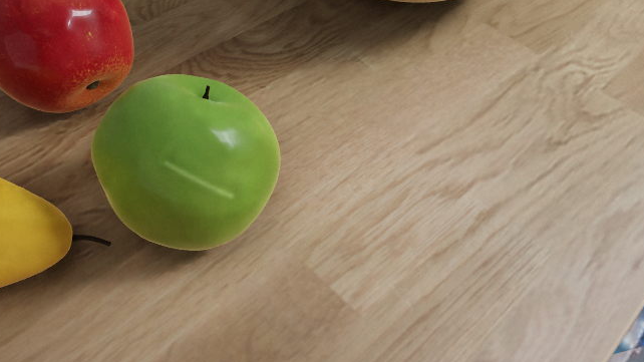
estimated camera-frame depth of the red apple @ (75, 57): 0.273 m
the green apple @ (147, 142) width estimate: 0.076 m
